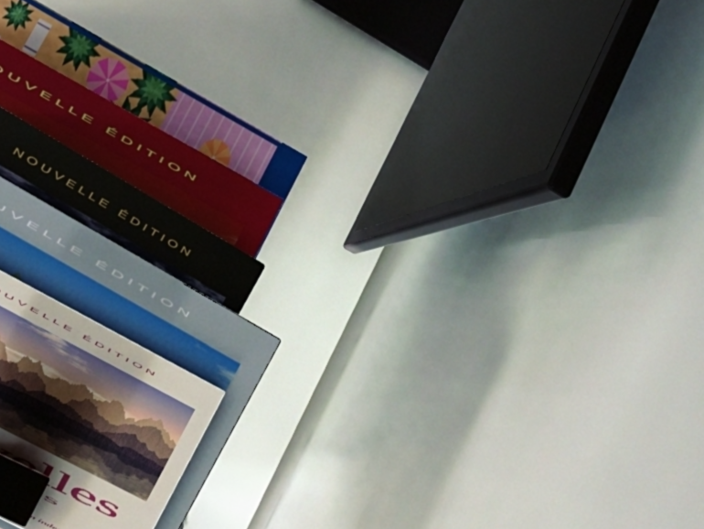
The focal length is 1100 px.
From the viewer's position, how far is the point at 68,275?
1.861 ft

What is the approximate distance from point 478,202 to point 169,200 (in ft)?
0.625

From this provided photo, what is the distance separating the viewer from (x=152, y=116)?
2.457 feet

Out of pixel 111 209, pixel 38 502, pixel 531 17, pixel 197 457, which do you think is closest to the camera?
pixel 38 502

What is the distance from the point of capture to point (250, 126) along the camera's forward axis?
770 mm

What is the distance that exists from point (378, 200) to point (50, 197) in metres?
0.313

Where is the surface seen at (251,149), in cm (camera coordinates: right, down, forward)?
(-7.0, -8.0, 76.9)

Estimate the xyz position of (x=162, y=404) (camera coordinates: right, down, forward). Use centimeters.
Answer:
(-9.8, 7.3, 56.7)

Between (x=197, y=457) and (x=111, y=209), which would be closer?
(x=197, y=457)

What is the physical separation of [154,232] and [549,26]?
0.903 ft

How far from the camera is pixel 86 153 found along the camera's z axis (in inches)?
26.31

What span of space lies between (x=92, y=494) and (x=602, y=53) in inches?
13.73

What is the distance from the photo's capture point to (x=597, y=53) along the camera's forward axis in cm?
59.1

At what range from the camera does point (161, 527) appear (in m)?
0.573

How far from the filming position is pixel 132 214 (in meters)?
0.622

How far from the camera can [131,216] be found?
0.622 metres

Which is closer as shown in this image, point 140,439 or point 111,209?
point 140,439

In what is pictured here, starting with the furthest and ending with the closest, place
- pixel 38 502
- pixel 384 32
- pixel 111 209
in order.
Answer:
pixel 384 32 → pixel 111 209 → pixel 38 502

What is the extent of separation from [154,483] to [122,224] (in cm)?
14.9

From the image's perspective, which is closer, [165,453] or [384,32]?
[165,453]

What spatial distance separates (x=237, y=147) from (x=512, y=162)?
8.73 inches

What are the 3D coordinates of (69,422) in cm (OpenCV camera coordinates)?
(-14.3, 8.0, 55.2)

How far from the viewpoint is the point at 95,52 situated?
2.428 ft
